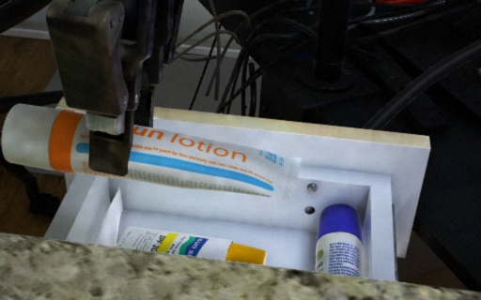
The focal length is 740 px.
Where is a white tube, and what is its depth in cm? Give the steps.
Location: (185, 160)
Edge pixels: (49, 138), (297, 180)
Apparent span = √((297 − 49)² + (180 − 138)²) = 252 px
Actual span ≈ 13.2 cm
Distance = focal length × actual span ÷ apparent span = 740 × 13.2 ÷ 252 = 38.8 cm
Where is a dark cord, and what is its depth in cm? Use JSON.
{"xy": [243, 75], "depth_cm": 86.3}
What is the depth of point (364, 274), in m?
0.554
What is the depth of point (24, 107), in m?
0.399
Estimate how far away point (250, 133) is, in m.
0.587
